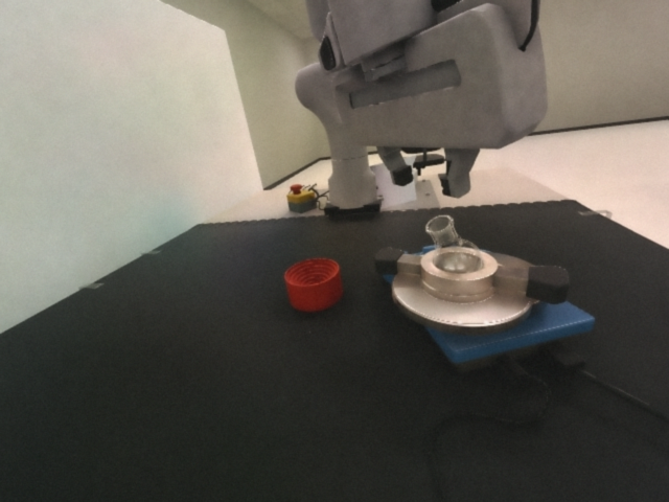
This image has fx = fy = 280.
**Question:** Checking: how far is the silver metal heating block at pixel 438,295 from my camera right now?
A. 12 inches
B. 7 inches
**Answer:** A

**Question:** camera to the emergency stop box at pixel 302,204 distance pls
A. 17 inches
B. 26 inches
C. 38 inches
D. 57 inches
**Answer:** C

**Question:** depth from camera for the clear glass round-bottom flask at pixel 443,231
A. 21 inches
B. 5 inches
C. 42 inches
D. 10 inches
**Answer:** D

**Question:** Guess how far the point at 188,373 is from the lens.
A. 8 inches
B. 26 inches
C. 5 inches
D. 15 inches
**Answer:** D

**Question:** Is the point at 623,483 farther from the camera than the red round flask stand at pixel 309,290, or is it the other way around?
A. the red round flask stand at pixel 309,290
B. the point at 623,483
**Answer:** A

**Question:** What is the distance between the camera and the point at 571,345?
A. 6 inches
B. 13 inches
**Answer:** B

